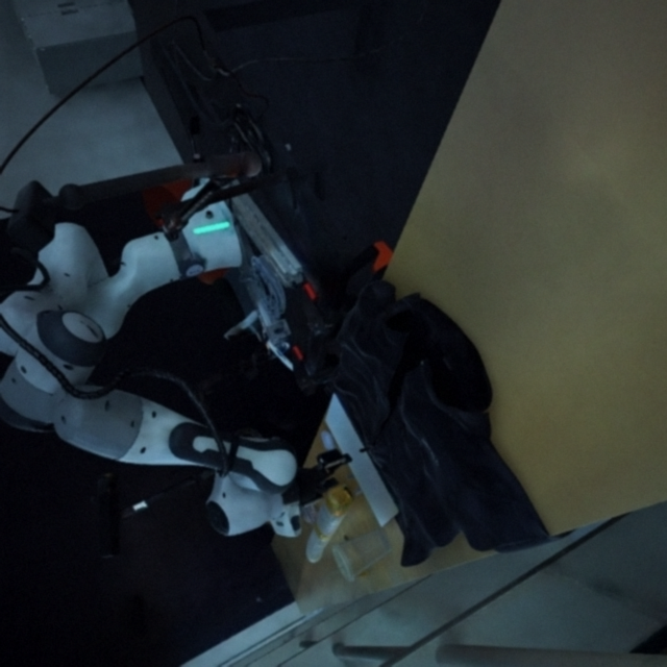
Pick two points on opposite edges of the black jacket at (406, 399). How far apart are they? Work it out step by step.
Real size ≈ 43.9 cm
Opposite edges: (355, 306), (490, 550)
Size in the image = √((490 − 355)² + (550 − 306)²) = 279 px
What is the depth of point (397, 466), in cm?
109.5
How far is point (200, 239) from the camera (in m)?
1.25
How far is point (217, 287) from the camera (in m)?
1.50
